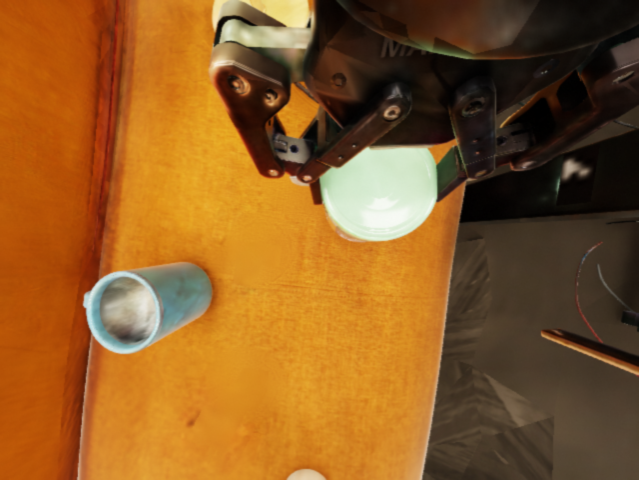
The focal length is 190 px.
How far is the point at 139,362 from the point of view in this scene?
285mm

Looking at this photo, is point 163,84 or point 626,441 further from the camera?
point 626,441

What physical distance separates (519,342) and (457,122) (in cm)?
103.2

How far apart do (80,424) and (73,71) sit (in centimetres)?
50.5

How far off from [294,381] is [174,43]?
1.672 ft

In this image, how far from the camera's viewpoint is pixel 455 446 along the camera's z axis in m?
0.727

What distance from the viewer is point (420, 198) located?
0.138 meters

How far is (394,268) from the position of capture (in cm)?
26.7

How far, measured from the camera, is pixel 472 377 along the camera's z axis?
718 millimetres

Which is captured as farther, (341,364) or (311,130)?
(341,364)

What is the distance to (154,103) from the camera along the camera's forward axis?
0.927 feet

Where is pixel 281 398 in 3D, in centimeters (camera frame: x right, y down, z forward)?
(-5.5, 22.5, 27.5)

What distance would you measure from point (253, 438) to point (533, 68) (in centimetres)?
43.0

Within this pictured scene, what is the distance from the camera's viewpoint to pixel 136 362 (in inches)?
11.26

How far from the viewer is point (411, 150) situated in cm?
14.0

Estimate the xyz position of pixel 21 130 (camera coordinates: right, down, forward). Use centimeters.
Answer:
(-30.9, -11.3, 20.0)

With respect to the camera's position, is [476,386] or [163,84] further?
[476,386]
